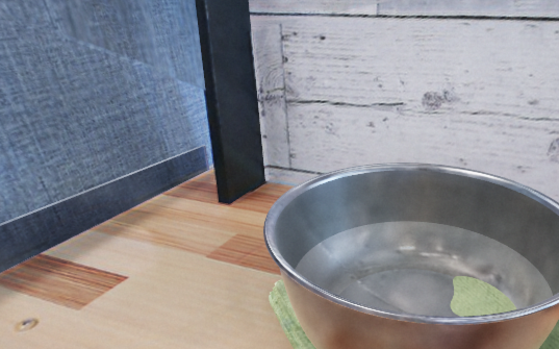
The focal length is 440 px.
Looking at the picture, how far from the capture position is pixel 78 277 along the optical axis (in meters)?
0.251

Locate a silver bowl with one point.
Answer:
[335,240]

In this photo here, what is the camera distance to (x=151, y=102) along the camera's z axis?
1.400ft

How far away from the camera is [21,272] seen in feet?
0.861

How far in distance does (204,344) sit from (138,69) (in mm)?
284

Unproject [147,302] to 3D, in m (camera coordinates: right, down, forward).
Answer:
(-0.061, 0.063, 0.223)

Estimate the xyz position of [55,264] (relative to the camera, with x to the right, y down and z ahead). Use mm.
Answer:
(-119, 51, 267)

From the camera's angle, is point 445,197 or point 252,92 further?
point 252,92

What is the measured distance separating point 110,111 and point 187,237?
0.519 feet

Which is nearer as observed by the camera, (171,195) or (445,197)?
(445,197)

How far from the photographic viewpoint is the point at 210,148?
0.499 m

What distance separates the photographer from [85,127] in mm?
376

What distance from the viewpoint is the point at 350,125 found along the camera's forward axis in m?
0.306

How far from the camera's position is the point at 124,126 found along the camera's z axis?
405 mm

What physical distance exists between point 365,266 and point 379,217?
2.6 cm

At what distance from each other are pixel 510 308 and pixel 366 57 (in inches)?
7.00

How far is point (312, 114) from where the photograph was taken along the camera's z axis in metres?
0.319
